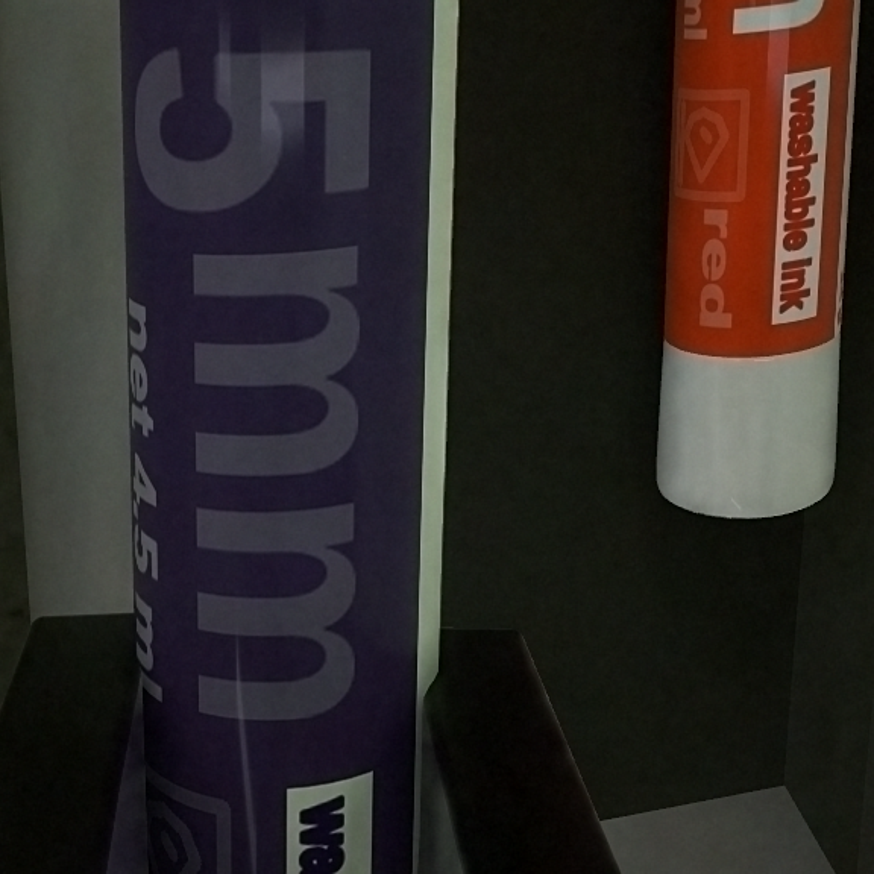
Tell me the gap between the fingertips and the red marker at pixel (x=780, y=213).
7.4 cm

